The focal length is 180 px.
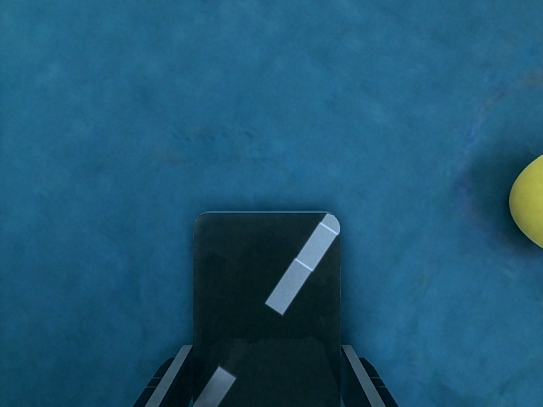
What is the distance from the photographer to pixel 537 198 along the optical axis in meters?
0.081

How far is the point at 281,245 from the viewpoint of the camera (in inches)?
3.57

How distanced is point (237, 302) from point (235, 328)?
0.013m

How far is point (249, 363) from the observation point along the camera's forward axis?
90 mm

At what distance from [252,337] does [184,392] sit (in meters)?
0.036

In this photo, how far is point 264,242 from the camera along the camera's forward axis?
91 mm

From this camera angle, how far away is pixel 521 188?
8.9 centimetres

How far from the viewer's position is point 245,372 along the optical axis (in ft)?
0.295

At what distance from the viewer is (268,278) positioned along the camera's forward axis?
0.091 metres

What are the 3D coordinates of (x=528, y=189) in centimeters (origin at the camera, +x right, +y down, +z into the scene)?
(11.8, -0.6, 8.5)

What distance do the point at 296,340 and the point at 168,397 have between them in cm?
5.5

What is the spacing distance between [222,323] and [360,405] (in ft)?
0.212

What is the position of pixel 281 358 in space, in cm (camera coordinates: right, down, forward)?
(0.5, 7.6, 9.0)

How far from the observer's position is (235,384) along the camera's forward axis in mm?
90

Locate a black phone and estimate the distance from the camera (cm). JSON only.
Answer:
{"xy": [288, 279], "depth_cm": 9.1}
